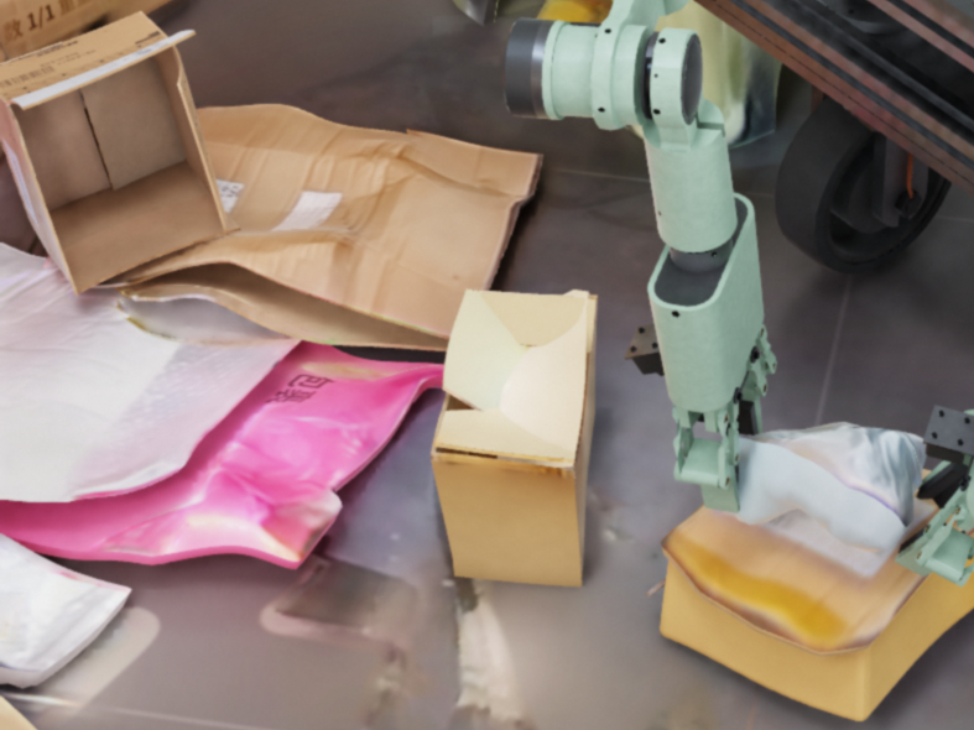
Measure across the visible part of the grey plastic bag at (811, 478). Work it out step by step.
Physical size ~ 11.2 cm
Edges: (738, 467), (913, 495)
Size in the image = sqrt((913 - 738)**2 + (495 - 467)**2) = 177 px
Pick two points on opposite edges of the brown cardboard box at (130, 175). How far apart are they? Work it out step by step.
Physical size ~ 17.1 cm
Edges: (78, 35), (160, 256)
Size in the image = sqrt((160 - 78)**2 + (256 - 35)**2) = 236 px
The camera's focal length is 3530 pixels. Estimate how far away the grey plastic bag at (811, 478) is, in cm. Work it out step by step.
Distance from the camera = focal length * physical size / size in the image = 3530 * 11.2 / 177 = 223.4 cm
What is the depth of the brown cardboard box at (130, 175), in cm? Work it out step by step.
Distance from the camera = focal length * physical size / size in the image = 3530 * 17.1 / 236 = 255.8 cm
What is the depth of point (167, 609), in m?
2.311
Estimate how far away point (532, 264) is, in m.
2.589
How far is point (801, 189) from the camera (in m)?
2.495
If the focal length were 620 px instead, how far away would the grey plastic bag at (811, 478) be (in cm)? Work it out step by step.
Distance from the camera = focal length * physical size / size in the image = 620 * 11.2 / 177 = 39.2 cm
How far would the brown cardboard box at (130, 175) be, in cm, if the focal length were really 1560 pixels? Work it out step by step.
Distance from the camera = focal length * physical size / size in the image = 1560 * 17.1 / 236 = 113.0 cm
